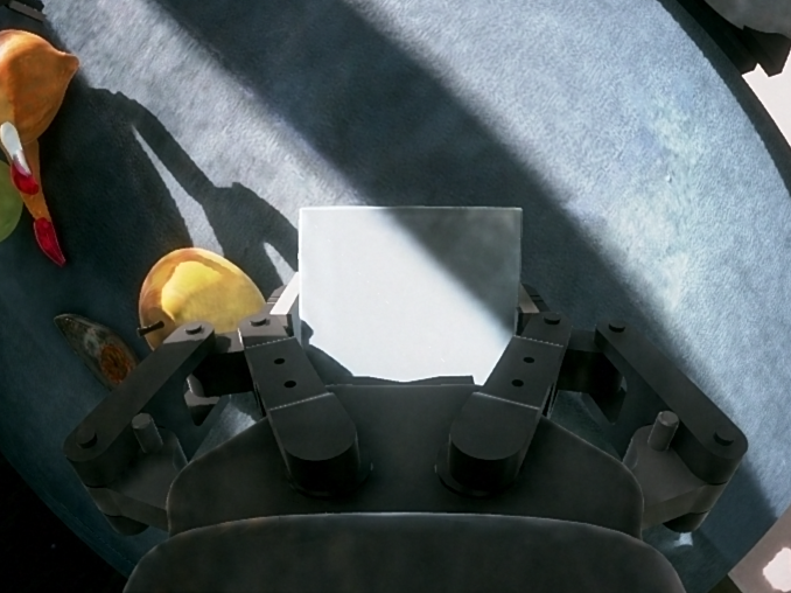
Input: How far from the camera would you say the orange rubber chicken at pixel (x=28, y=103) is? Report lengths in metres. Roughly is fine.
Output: 0.17
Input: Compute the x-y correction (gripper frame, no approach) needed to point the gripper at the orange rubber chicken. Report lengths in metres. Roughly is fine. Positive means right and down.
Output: (-0.24, -0.10)
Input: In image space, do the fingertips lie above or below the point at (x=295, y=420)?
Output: above
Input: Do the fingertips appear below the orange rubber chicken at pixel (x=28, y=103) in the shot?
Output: yes
